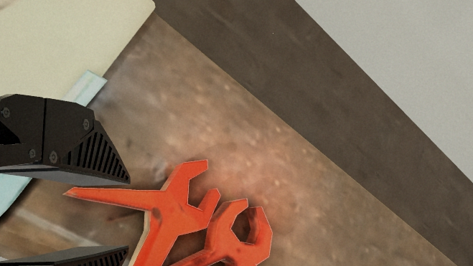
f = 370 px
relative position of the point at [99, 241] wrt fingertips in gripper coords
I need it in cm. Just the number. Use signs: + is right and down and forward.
-5, 2, 9
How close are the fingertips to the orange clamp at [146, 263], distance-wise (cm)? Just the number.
10
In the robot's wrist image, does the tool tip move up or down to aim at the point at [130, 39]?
up
